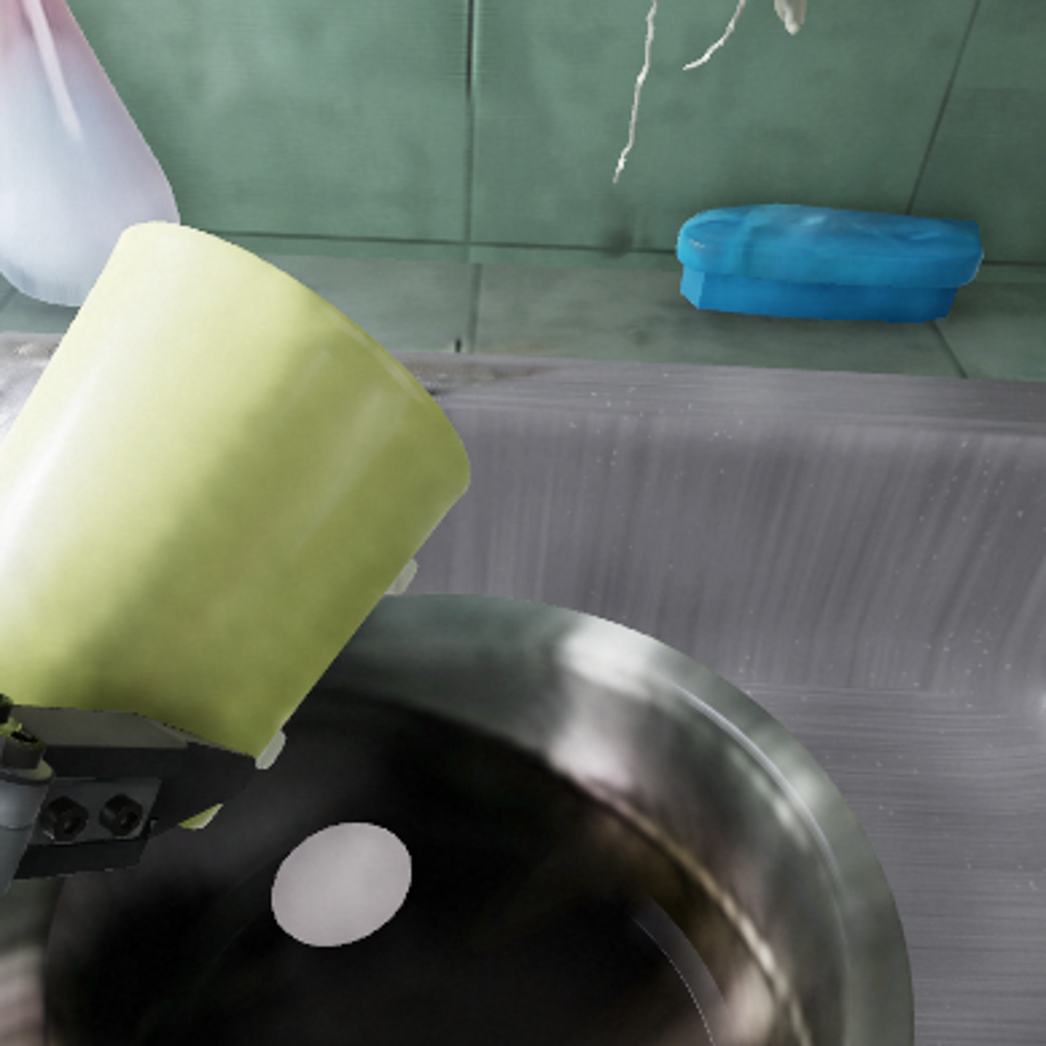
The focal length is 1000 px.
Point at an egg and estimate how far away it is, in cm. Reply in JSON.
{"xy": [372, 877], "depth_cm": 35.5}
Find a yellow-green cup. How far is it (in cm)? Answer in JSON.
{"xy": [149, 450], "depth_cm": 16.1}
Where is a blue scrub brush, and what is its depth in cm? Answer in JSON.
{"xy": [856, 275], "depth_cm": 42.8}
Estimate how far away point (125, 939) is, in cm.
31.1
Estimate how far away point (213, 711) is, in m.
0.171
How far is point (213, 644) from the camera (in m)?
0.166
